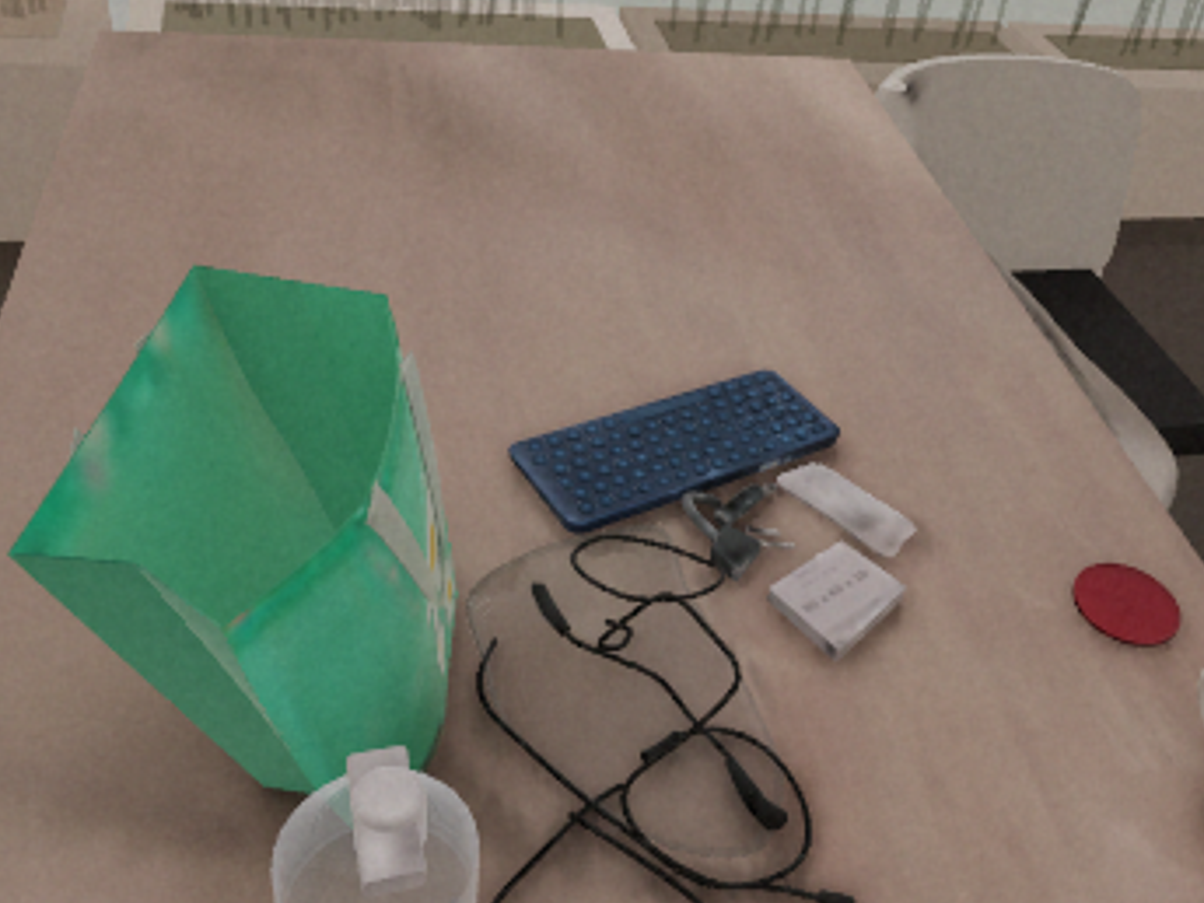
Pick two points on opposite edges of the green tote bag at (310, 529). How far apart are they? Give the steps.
Real size ≈ 26.0 cm
Edge pixels: (118, 385), (450, 634)
Apparent size = √((450 - 118)² + (634 - 385)²) = 415 px
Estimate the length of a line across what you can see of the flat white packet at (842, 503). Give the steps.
Real size ≈ 11.5 cm
Edge pixels: (791, 469), (902, 543)
Apparent size = √((902 - 791)² + (543 - 469)²) = 133 px
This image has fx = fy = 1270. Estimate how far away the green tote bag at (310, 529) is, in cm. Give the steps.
Distance = focal length · real size / apparent size = 1270 · 26.0 / 415 = 79.6 cm
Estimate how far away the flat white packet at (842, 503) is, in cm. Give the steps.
Distance = focal length · real size / apparent size = 1270 · 11.5 / 133 = 109.8 cm
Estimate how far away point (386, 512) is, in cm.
64.6
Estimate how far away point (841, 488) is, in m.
1.067
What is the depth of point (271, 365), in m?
0.810
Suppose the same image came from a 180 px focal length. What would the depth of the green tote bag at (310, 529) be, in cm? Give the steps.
Distance = focal length · real size / apparent size = 180 · 26.0 / 415 = 11.3 cm
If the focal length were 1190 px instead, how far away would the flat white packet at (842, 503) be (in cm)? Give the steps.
Distance = focal length · real size / apparent size = 1190 · 11.5 / 133 = 102.9 cm
